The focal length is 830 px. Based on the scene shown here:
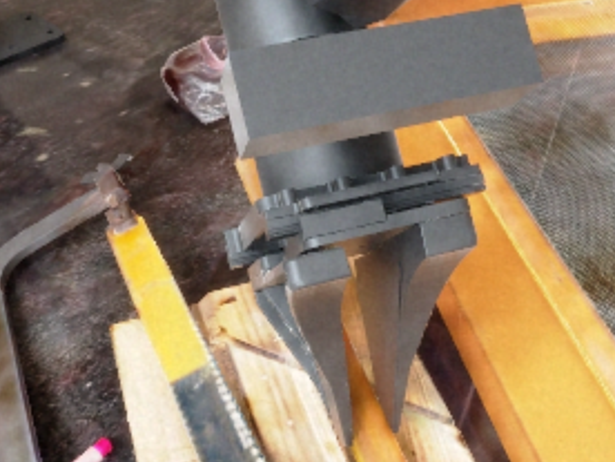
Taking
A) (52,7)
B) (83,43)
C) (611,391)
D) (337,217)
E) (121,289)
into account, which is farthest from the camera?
(52,7)

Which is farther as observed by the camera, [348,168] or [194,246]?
[194,246]

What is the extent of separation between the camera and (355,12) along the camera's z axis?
11.42 inches

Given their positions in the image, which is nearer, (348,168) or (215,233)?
(348,168)

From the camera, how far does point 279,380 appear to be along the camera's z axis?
41.9 cm

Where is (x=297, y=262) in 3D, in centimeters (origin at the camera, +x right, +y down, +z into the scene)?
(-0.3, 1.0, 27.0)

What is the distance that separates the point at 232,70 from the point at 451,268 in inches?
4.72

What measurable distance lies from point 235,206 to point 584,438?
11.65 inches

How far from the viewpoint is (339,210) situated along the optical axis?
0.906 feet

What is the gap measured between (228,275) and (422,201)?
271 millimetres

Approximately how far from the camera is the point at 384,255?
0.328 metres

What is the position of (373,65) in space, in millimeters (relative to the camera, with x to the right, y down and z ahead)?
(19, -47, 234)

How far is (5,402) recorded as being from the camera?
1.478 feet

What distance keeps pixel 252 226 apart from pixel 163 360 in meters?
0.154

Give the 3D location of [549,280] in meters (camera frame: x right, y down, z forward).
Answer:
(0.138, 0.028, 0.467)

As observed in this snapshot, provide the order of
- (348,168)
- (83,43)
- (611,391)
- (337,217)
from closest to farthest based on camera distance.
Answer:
1. (337,217)
2. (348,168)
3. (611,391)
4. (83,43)

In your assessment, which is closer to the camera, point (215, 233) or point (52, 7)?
point (215, 233)

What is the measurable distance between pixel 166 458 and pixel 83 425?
0.269 ft

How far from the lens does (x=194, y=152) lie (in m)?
0.644

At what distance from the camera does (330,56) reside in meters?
0.232

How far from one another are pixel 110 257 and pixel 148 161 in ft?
0.353

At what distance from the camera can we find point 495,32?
0.242 meters

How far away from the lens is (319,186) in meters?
0.291
